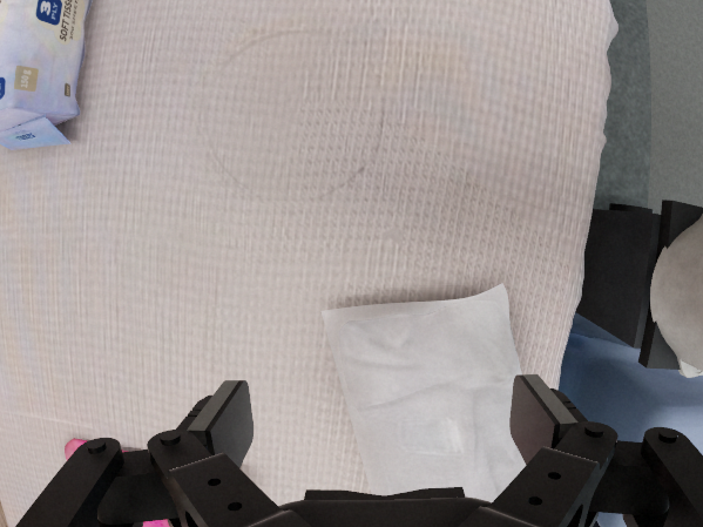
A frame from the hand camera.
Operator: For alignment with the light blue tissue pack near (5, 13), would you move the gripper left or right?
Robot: Left.
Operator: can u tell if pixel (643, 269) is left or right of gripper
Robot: Right.
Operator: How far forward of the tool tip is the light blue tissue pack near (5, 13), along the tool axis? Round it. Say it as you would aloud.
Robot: Seventeen centimetres.
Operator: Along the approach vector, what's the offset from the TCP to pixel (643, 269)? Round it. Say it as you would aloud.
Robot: Twenty-eight centimetres.
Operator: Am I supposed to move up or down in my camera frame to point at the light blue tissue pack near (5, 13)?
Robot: Up.
